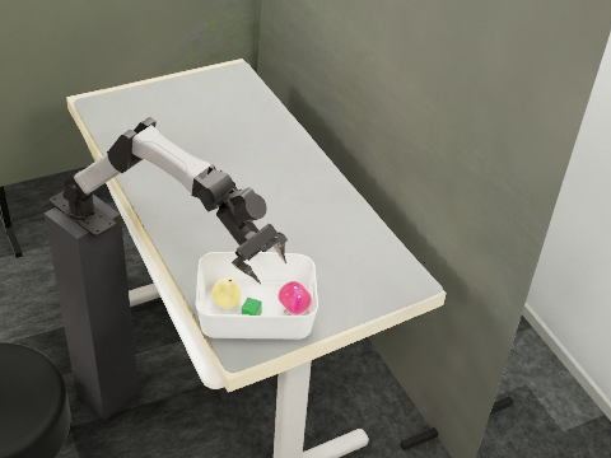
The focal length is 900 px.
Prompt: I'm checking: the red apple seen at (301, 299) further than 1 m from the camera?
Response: Yep.

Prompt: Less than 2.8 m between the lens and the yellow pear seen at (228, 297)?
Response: Yep.

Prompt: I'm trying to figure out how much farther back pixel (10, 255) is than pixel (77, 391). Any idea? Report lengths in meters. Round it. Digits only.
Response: 0.5

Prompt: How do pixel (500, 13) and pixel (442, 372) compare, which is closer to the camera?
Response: pixel (500, 13)

